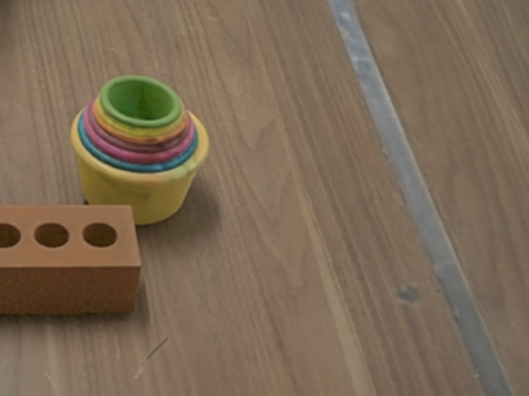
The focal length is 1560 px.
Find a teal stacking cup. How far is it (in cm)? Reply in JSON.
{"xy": [93, 148], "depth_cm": 95.6}
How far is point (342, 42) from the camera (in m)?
1.164
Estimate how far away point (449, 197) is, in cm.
104.1
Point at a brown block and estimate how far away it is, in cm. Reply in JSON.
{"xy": [79, 277], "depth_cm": 90.0}
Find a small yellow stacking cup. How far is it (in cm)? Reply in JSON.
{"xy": [121, 126], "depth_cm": 94.4}
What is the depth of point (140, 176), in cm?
94.8
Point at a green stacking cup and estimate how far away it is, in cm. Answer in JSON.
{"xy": [147, 94], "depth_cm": 98.0}
